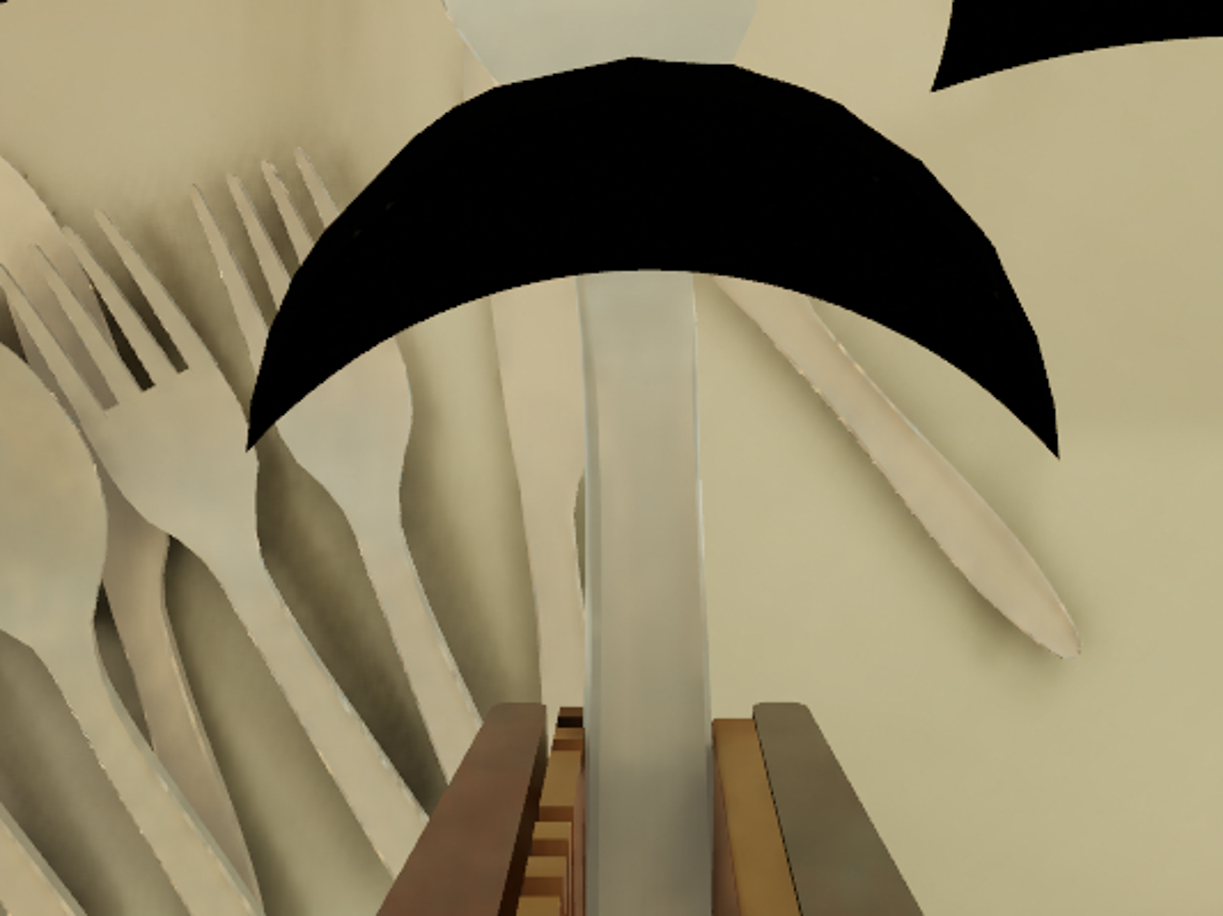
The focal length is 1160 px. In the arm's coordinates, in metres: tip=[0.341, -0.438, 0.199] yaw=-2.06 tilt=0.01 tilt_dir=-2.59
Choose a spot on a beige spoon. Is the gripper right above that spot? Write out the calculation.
Beige spoon: at (21, 531)
Spot straight below the gripper: (646, 500)
Error right in the picture ~ -0.108 m
Error up in the picture ~ -0.004 m
Picture right, in the arm's axes = (cos(yaw), sin(yaw)) = (cos(-2.06), sin(-2.06)) = (-0.470, -0.883)
Picture up, in the arm's axes = (-sin(yaw), cos(yaw)) = (0.883, -0.470)
Move = error right * picture right + error up * picture up = -0.108 * (-0.470, -0.883) + (-0.004) * (0.883, -0.470) = (0.047, 0.097) m
Target = tip + move = (0.341, -0.438) + (0.047, 0.097) = (0.388, -0.341) m
Distance to move = sqrt(0.047**2 + 0.097**2) = 0.108 m
Lined up (within 0.02 m)? 0.108 >= 0.02, so no
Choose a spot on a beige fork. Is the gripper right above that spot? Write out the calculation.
Beige fork: at (180, 448)
Spot straight below the gripper: (646, 500)
Error right in the picture ~ -0.079 m
Error up in the picture ~ 0.010 m
Picture right, in the arm's axes = (cos(yaw), sin(yaw)) = (cos(-2.06), sin(-2.06)) = (-0.470, -0.883)
Picture up, in the arm's axes = (-sin(yaw), cos(yaw)) = (0.883, -0.470)
Move = error right * picture right + error up * picture up = -0.079 * (-0.470, -0.883) + 0.010 * (0.883, -0.470) = (0.046, 0.065) m
Target = tip + move = (0.341, -0.438) + (0.046, 0.065) = (0.387, -0.373) m
Distance to move = sqrt(0.046**2 + 0.065**2) = 0.080 m
Lined up (within 0.02 m)? 0.080 >= 0.02, so no
